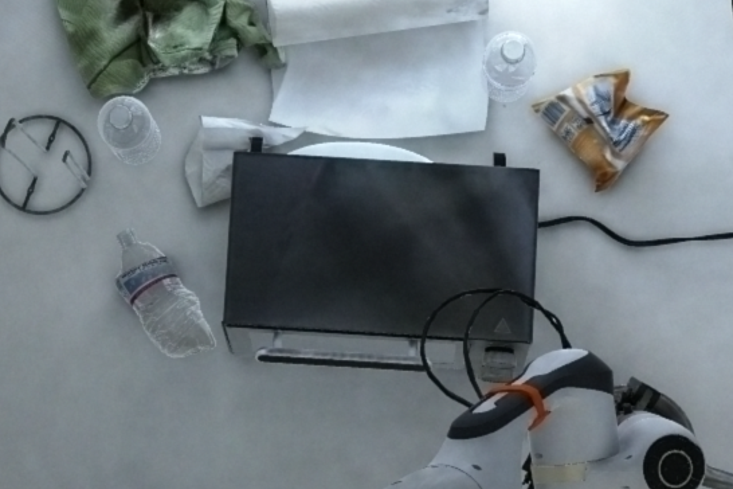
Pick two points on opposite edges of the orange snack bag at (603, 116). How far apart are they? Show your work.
True size ≈ 11.2 cm
Endpoints: (578, 83), (633, 155)
Size in the image = √((633 − 578)² + (155 − 83)²) = 91 px
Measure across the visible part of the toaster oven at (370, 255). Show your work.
True size ≈ 35.6 cm
Endpoints: (227, 247), (535, 266)
Size in the image = √((535 − 227)² + (266 − 247)²) = 309 px
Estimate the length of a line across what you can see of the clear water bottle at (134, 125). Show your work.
True size ≈ 6.3 cm
Endpoints: (107, 145), (151, 115)
Size in the image = √((151 − 107)² + (145 − 115)²) = 53 px
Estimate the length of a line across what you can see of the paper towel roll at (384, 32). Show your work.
True size ≈ 27.5 cm
Endpoints: (271, 38), (481, 27)
Size in the image = √((481 − 271)² + (38 − 27)²) = 210 px
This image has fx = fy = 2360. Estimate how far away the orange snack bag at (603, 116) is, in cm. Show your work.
Distance = focal length × true size ÷ size in the image = 2360 × 11.2 ÷ 91 = 290.5 cm
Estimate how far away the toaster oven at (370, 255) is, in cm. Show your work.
Distance = focal length × true size ÷ size in the image = 2360 × 35.6 ÷ 309 = 271.9 cm
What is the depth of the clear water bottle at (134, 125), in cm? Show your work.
Distance = focal length × true size ÷ size in the image = 2360 × 6.3 ÷ 53 = 280.5 cm
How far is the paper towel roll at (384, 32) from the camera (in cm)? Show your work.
Distance = focal length × true size ÷ size in the image = 2360 × 27.5 ÷ 210 = 309.0 cm
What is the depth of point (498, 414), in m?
2.358
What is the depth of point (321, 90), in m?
2.941
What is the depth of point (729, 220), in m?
2.923
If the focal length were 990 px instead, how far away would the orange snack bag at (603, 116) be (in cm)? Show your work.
Distance = focal length × true size ÷ size in the image = 990 × 11.2 ÷ 91 = 121.8 cm
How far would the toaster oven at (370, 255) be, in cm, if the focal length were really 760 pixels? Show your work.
Distance = focal length × true size ÷ size in the image = 760 × 35.6 ÷ 309 = 87.6 cm
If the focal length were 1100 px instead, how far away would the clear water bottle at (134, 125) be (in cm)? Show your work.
Distance = focal length × true size ÷ size in the image = 1100 × 6.3 ÷ 53 = 130.8 cm
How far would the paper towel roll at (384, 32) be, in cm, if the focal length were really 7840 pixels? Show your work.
Distance = focal length × true size ÷ size in the image = 7840 × 27.5 ÷ 210 = 1026.7 cm
